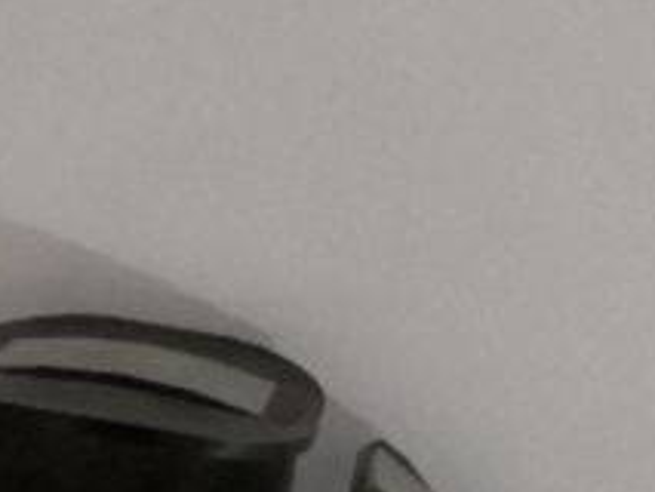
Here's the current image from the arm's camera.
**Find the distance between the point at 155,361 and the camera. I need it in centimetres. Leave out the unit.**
9.5

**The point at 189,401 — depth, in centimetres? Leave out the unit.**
9.1

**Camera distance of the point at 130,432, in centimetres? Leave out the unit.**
8.3

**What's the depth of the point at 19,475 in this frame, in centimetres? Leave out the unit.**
8.5

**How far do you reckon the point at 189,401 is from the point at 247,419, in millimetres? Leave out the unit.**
5

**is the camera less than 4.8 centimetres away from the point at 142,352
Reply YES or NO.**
NO

